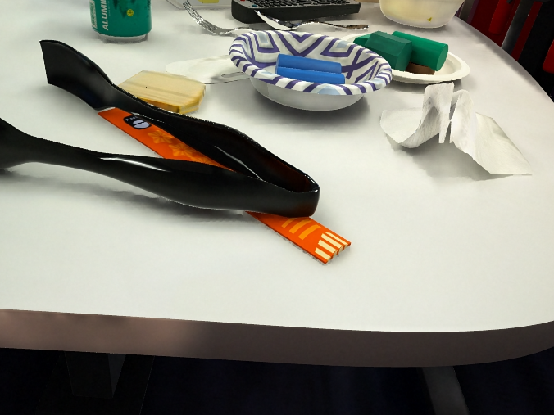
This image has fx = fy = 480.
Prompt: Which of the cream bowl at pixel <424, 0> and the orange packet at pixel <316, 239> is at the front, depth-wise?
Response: orange packet

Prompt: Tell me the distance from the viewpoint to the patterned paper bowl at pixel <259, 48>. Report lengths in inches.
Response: 18.5

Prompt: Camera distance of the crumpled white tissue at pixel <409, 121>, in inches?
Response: 17.0

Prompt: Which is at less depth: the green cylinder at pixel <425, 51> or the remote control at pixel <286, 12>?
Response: green cylinder

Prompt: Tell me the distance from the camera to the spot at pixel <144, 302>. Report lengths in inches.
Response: 8.9

